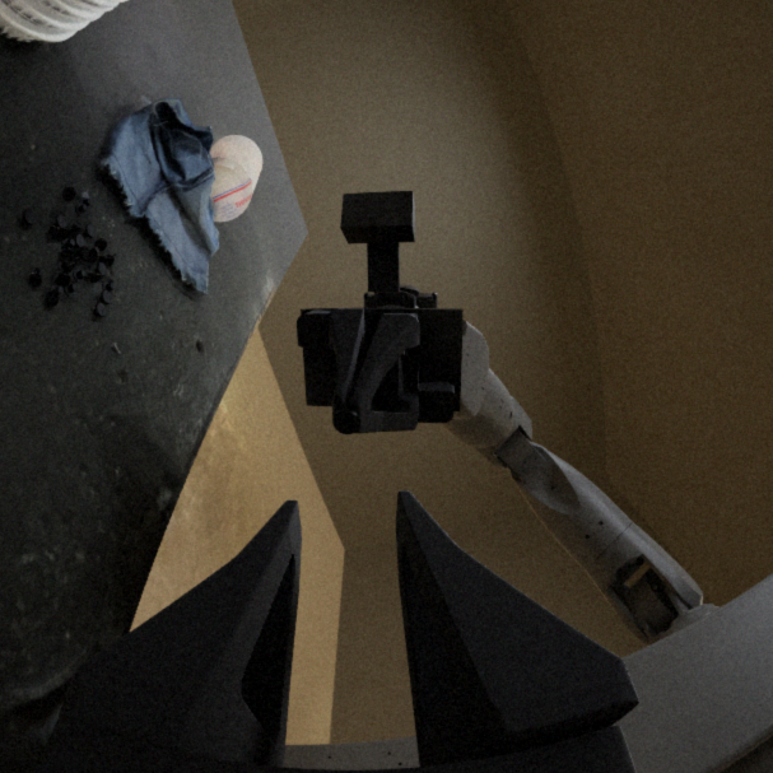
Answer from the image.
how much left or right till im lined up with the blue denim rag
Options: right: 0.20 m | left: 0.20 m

left: 0.20 m

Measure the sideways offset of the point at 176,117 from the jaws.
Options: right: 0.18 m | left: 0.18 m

left: 0.18 m

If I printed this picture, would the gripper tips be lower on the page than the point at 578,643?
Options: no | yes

no

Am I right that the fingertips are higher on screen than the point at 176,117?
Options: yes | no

no

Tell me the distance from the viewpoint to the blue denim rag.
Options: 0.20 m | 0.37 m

0.37 m

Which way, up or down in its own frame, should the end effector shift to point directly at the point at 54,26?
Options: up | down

up

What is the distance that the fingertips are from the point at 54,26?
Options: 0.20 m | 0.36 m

0.36 m

